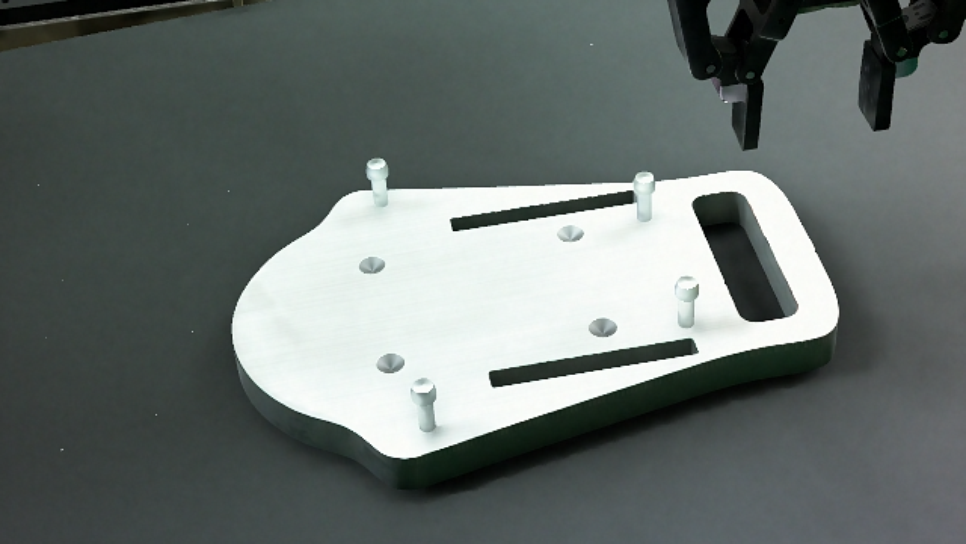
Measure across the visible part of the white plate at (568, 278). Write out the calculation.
Real size ≈ 28.3 cm
Opposite edges: (238, 371), (790, 204)
Apparent size = √((790 − 238)² + (371 − 204)²) = 577 px
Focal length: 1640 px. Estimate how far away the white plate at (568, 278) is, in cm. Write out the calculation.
Distance = focal length × real size / apparent size = 1640 × 28.3 / 577 = 80.4 cm
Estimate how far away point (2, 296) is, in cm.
83.2
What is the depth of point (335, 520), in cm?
70.8
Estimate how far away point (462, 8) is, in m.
1.01
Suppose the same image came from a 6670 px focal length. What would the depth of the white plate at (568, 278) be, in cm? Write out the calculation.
Distance = focal length × real size / apparent size = 6670 × 28.3 / 577 = 327.1 cm
